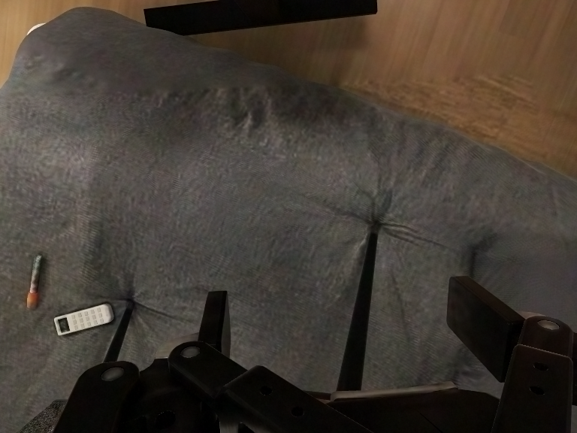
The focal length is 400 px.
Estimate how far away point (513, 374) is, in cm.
8.7
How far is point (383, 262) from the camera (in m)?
0.853
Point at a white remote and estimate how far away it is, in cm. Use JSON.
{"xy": [88, 319], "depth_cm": 93.5}
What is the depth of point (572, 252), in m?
0.830
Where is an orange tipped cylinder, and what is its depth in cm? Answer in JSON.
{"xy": [37, 271], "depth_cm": 91.7}
